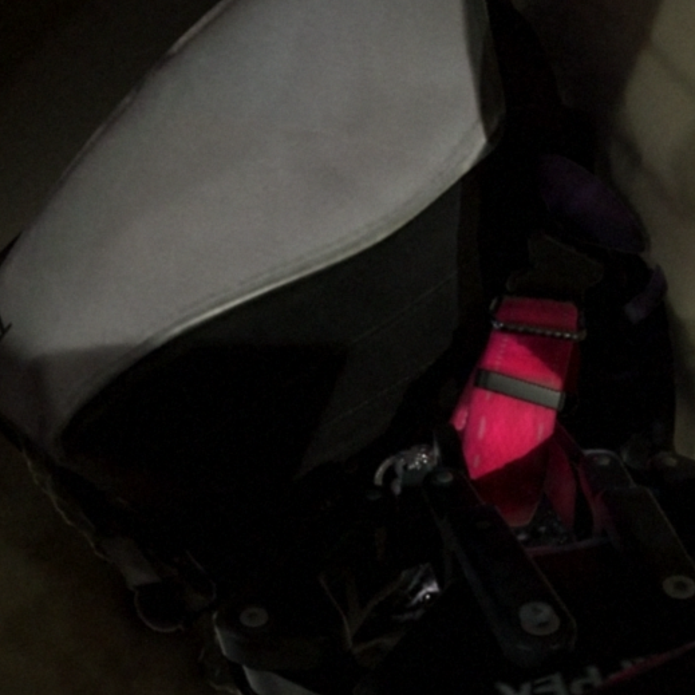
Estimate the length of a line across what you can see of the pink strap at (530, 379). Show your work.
Physical span ~ 4.2 cm
Opposite edges: (478, 361), (578, 396)
Span in pixels = sqrt((578 - 478)**2 + (396 - 361)**2) = 106 px
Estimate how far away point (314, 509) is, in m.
0.213
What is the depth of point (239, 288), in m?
0.112
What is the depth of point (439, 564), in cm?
12.2
